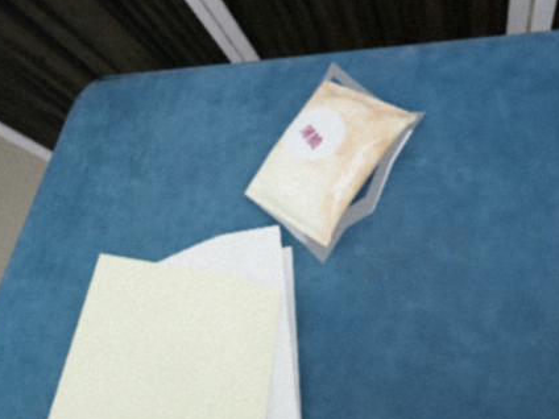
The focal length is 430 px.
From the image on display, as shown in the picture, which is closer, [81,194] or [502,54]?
[502,54]

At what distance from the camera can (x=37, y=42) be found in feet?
2.09

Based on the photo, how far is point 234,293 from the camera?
1.186 ft

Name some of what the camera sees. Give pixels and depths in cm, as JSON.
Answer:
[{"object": "pale yellow paper", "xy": [189, 380], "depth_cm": 35.3}, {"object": "beige snack bag", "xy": [319, 170], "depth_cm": 34.8}]

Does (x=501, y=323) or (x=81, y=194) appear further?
(x=81, y=194)

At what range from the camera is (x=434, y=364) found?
296 millimetres

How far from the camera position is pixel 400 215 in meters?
0.34

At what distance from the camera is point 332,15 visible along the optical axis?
0.58 m

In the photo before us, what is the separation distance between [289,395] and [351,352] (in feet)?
0.18

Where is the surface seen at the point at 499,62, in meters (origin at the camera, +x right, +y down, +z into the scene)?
(0.174, -0.117, 0.354)

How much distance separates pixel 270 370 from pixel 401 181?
7.00 inches

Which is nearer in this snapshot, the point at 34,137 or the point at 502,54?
the point at 502,54

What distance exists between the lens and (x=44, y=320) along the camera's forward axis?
1.450 feet

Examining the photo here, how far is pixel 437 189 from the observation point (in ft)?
1.10

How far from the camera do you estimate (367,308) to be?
0.32 metres

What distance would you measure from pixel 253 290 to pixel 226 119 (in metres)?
0.19

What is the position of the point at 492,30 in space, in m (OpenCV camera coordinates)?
(0.274, -0.231, 0.575)

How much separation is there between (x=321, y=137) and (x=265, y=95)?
0.11m
